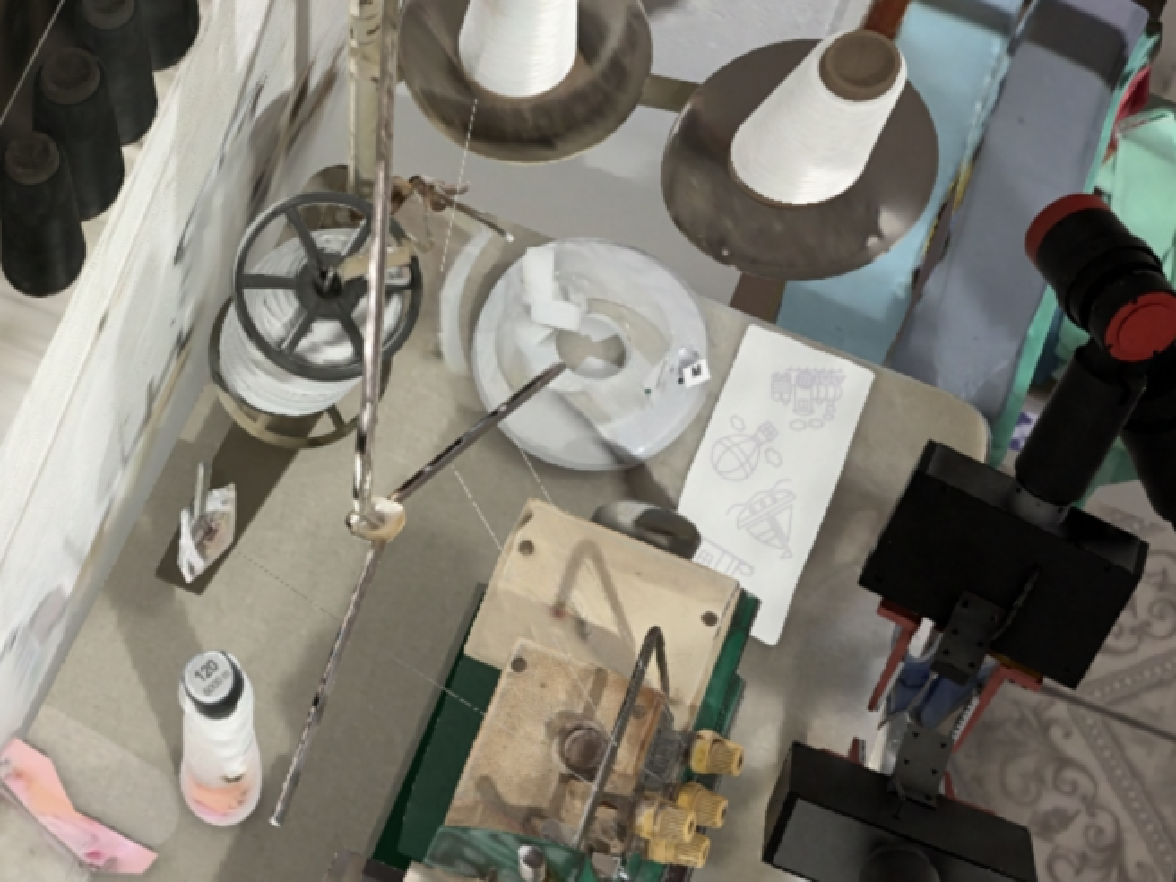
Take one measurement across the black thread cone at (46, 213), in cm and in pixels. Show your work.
Real span ≈ 4.1 cm
Edges: (0, 215), (78, 212)
Span in pixels = √((78 - 0)² + (215 - 212)²) = 78 px
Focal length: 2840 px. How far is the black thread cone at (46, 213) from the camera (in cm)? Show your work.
Depth = focal length × real span / span in pixels = 2840 × 4.1 / 78 = 149.3 cm
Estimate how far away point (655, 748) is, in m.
1.657
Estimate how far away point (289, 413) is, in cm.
184.1
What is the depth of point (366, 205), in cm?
172.9
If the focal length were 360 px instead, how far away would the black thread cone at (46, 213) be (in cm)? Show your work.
Depth = focal length × real span / span in pixels = 360 × 4.1 / 78 = 18.9 cm
